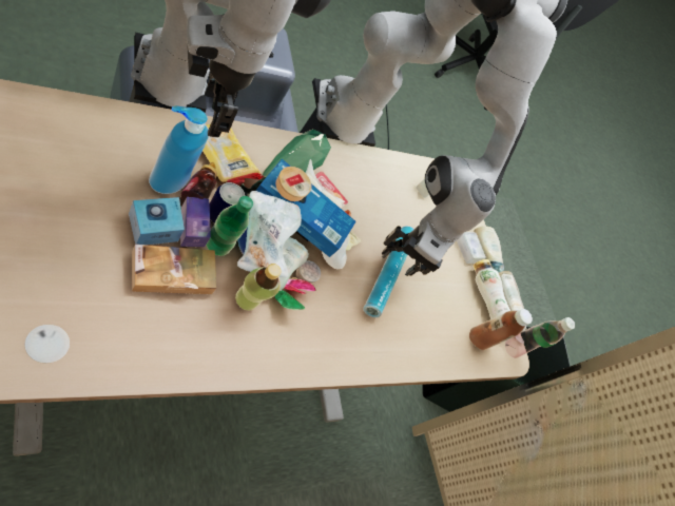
Looking at the light blue box at x=153, y=230 and the blue tube at x=370, y=308, what sits nearer the lens is the light blue box.
Measured point to point, the blue pump bottle at x=167, y=181 and the blue tube at x=370, y=308 are 0.55 m apart.
The spot at pixel x=565, y=505 and the light blue box at x=153, y=230 sit about 1.29 m from each other.
The camera sees the white bottle at x=498, y=305 at a depth of 1.53 m.
Of the spot at pixel x=412, y=313 and the blue pump bottle at x=167, y=181, the camera is closer to the blue pump bottle at x=167, y=181.
